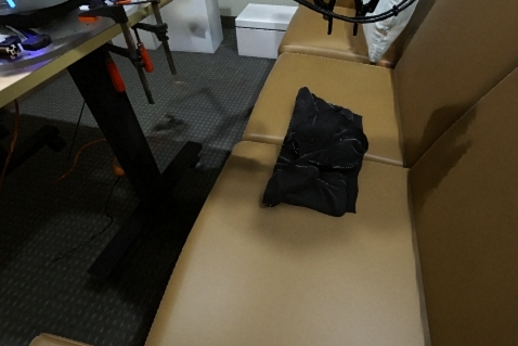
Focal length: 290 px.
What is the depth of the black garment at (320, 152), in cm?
74.4
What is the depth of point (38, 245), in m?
1.12
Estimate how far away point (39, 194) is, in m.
1.29
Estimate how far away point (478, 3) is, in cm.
73.5
